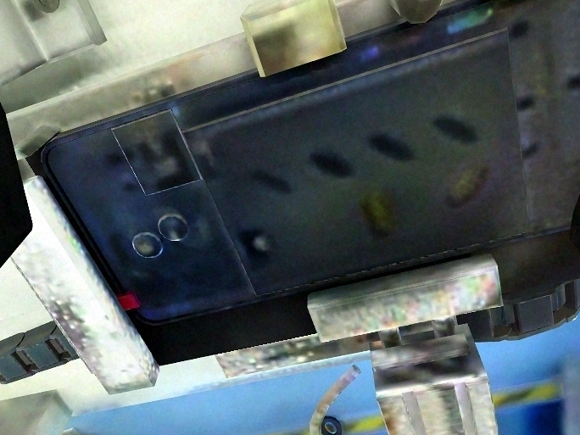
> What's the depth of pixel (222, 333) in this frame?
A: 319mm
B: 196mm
B
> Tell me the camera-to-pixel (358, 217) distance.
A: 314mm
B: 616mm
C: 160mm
C
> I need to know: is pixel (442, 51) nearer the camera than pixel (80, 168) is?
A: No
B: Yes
B
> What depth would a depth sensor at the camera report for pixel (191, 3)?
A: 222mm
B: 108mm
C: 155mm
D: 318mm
A
